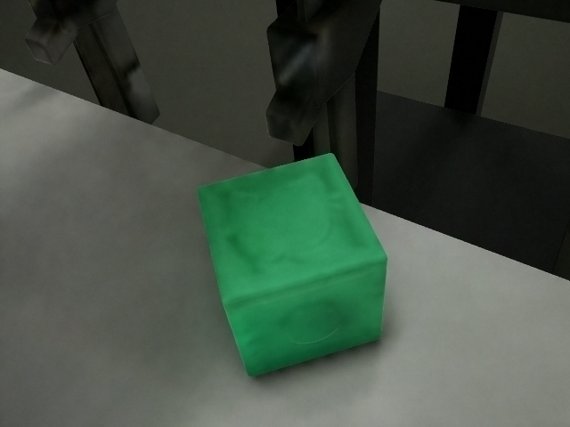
Measured across, the green cube @ (x=264, y=251) comes to 53 mm.
